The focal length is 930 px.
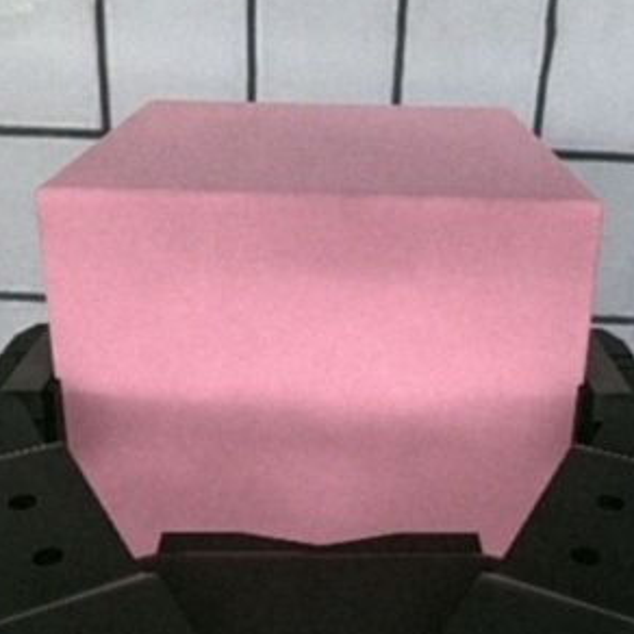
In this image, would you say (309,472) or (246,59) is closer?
(309,472)

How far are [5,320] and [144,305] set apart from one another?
0.550ft

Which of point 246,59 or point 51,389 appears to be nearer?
point 51,389

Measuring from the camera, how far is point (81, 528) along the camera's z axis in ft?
0.27

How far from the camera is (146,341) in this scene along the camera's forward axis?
119mm

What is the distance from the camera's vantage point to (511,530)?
0.422 feet

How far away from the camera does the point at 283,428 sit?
123mm

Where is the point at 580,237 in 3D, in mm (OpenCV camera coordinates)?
(32, -10, 112)

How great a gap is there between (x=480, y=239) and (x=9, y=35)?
172mm

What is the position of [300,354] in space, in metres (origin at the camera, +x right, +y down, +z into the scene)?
(-0.002, 0.005, 0.119)

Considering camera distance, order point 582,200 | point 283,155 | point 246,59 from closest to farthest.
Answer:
point 582,200 < point 283,155 < point 246,59

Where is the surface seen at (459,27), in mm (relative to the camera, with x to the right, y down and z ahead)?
(36, -74, 235)

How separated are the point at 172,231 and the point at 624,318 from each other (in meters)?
0.18

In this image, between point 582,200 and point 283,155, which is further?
point 283,155

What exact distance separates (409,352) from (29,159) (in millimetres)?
167

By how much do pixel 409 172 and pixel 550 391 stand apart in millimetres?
34

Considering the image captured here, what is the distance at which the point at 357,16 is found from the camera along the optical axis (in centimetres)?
23.6

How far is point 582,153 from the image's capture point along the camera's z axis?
0.25 m

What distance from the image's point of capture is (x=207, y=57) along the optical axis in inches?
9.47

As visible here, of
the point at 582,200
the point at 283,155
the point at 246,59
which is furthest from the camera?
the point at 246,59

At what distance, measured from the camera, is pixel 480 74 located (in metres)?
0.24

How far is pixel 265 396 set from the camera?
0.12 meters
